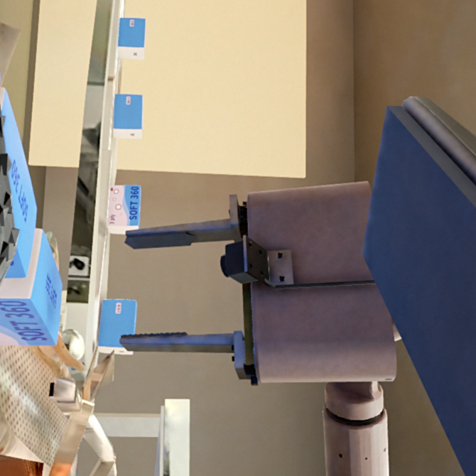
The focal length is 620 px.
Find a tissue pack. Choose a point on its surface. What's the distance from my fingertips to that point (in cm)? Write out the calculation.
Where the fingertips would meet: pixel (192, 178), depth ≈ 9.2 cm
Tissue pack: pixel (131, 126), depth ≈ 190.5 cm
Ahead = object depth - fingertip depth = 190.5 - 9.2 = 181.3 cm
Right of the fingertips ≈ -19.1 cm
Down from the fingertips ≈ -19.8 cm
Total distance = sqrt(ahead^2 + right^2 + down^2) = sqrt(181.3^2 + (-19.1)^2 + (-19.8)^2) = 183.4 cm
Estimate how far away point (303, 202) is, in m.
0.480
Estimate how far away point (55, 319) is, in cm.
52.7
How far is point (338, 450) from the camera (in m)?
0.717
